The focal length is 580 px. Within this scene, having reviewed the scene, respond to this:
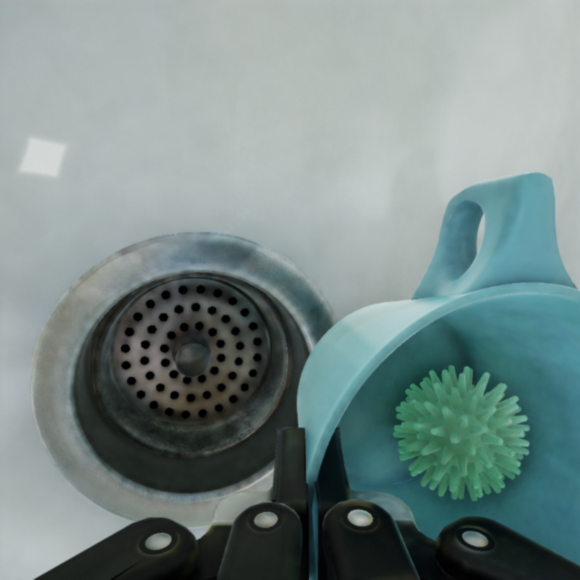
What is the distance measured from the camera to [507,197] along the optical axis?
0.415ft

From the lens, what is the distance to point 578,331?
0.485ft

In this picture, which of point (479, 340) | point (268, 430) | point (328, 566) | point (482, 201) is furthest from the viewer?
point (268, 430)

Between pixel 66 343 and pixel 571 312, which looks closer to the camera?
pixel 571 312

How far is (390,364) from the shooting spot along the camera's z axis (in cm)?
19.0

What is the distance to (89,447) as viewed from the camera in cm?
21.2

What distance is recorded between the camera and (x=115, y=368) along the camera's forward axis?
0.828 feet

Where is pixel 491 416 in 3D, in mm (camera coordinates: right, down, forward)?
(59, 37, 172)

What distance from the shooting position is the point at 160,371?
25.7cm

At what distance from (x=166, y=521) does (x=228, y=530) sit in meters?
0.01

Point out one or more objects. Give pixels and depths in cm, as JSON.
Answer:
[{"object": "green spiky ball", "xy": [440, 433], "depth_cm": 16.7}]

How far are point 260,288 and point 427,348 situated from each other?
6.5 centimetres

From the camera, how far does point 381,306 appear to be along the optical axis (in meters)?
0.17

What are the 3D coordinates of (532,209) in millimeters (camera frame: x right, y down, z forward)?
(52, -17, 126)

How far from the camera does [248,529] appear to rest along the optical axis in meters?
0.10

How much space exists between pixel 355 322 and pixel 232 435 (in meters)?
0.11

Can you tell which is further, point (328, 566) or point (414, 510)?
point (414, 510)

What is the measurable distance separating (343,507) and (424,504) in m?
0.10
